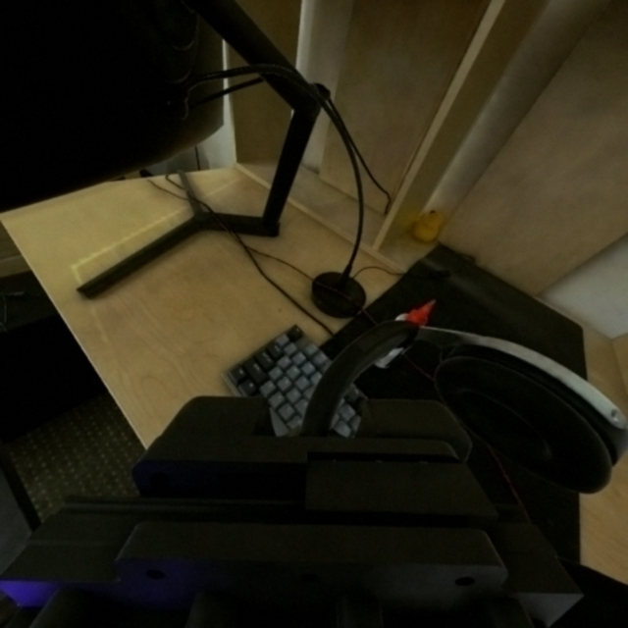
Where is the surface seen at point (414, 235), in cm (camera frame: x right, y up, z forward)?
(31.4, 24.6, 65.7)

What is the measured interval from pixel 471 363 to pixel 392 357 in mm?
182

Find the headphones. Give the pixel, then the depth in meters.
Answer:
[557,403], 0.118 meters

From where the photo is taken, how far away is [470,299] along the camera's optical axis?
496 millimetres

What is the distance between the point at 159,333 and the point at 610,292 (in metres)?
0.994

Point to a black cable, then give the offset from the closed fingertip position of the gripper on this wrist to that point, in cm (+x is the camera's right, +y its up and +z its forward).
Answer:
(206, 98), offset (-18.9, 46.4, 22.3)

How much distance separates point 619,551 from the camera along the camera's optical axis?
0.267m

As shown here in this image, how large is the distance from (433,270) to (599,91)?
38.8cm

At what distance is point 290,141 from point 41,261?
0.480m

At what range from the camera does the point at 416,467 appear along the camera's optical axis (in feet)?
0.123

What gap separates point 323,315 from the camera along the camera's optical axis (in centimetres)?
41.1

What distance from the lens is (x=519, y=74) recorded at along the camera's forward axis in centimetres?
44.9

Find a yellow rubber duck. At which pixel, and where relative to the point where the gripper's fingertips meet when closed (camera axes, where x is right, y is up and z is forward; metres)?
(418, 228), offset (0.319, 0.344, 0.492)

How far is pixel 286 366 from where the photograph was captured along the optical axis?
11.55 inches

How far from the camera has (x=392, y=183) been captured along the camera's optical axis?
2.170 feet

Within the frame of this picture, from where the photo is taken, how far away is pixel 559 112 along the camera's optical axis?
1.353 feet

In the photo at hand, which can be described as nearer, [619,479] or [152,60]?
[152,60]

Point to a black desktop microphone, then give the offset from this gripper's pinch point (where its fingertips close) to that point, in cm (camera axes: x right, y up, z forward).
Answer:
(330,281), offset (3.5, 15.2, 29.6)

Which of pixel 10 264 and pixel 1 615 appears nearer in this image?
pixel 1 615

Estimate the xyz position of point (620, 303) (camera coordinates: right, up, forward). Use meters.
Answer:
(0.756, 0.025, 0.520)

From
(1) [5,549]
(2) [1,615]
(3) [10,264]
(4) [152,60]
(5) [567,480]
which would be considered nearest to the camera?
(5) [567,480]
